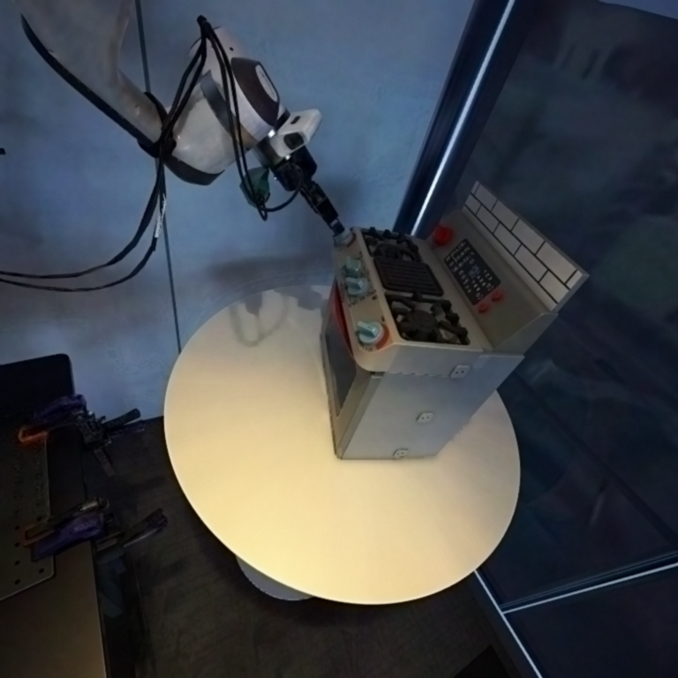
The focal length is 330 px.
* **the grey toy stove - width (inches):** 21.2
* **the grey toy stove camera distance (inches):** 22.9
